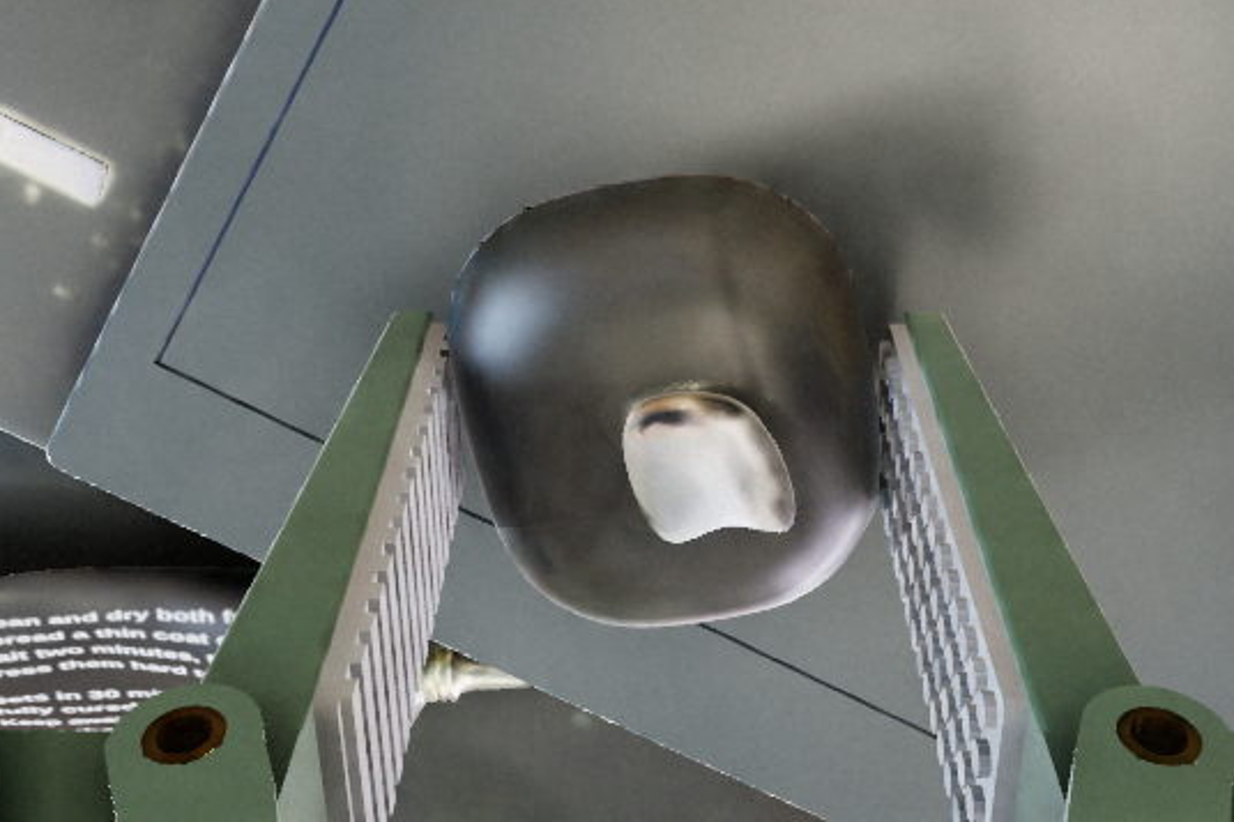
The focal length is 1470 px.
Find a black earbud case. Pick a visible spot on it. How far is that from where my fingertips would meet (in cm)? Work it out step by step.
Where the fingertips would meet: pixel (667, 394), depth: about 18.3 cm
Black earbud case: pixel (675, 438), depth: about 15.9 cm
Forward = object depth - fingertip depth = 15.9 - 18.3 = -2.4 cm
Right of the fingertips: about 0.1 cm
Down from the fingertips: about 0.3 cm
Straight-line distance = sqrt(forward^2 + right^2 + down^2) = sqrt((-2.4)^2 + 0.1^2 + 0.3^2) = 2.4 cm
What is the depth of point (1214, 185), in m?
0.19
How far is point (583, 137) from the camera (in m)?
0.19
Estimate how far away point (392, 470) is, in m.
0.15
